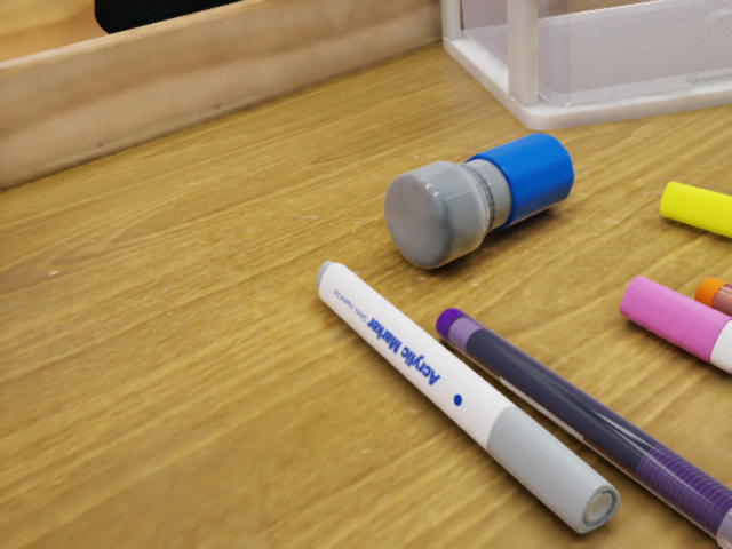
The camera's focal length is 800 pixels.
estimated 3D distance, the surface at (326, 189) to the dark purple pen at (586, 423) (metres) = 0.179
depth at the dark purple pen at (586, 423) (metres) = 0.183
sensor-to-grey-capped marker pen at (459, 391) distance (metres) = 0.193
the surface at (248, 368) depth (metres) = 0.230
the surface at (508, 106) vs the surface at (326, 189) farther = surface at (508, 106)
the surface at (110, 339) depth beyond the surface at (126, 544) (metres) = 0.074
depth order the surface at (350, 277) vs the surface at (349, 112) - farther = surface at (349, 112)
